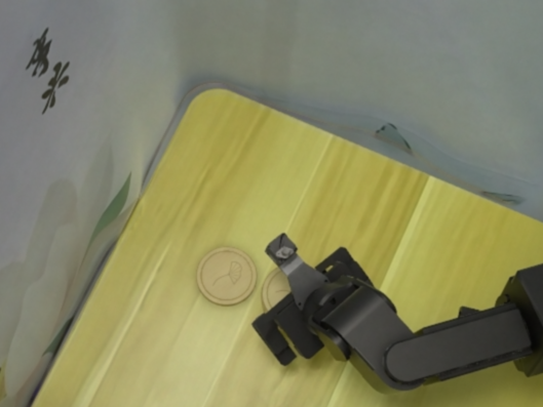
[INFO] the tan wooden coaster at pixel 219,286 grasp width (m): 0.08
